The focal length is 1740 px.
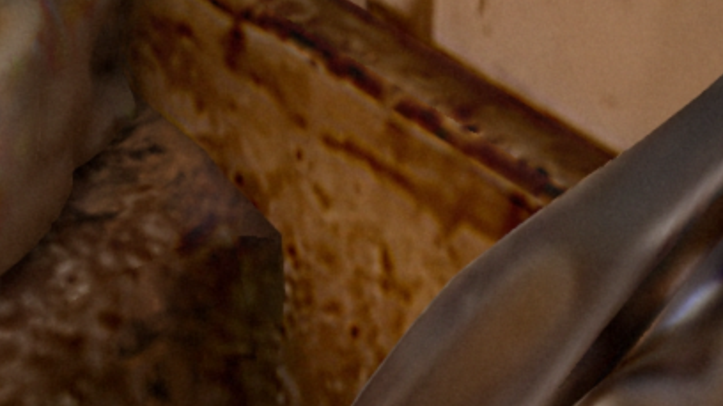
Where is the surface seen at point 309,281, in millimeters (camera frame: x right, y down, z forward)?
(-12, 18, 400)

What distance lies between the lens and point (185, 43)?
16.13 inches

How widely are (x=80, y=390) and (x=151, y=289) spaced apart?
28 mm

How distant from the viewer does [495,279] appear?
0.19m

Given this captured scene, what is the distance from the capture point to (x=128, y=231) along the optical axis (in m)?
0.40

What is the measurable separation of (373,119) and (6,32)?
8.1 cm

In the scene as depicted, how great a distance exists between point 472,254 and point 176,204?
0.09m

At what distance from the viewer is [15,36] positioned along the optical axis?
0.37 metres

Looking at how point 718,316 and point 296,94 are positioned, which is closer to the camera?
point 718,316

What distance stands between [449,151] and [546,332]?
0.553 feet

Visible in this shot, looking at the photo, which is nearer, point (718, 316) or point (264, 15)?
point (718, 316)

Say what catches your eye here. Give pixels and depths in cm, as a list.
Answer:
- metal tap lever (681,183): 17.8 cm

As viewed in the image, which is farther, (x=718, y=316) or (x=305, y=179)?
(x=305, y=179)

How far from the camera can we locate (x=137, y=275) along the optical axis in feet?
1.31

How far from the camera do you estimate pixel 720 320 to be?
0.18 metres

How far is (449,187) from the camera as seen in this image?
1.161ft

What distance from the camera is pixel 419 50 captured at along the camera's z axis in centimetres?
37.1

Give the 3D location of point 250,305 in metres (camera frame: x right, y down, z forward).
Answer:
(-0.026, 0.024, 0.414)
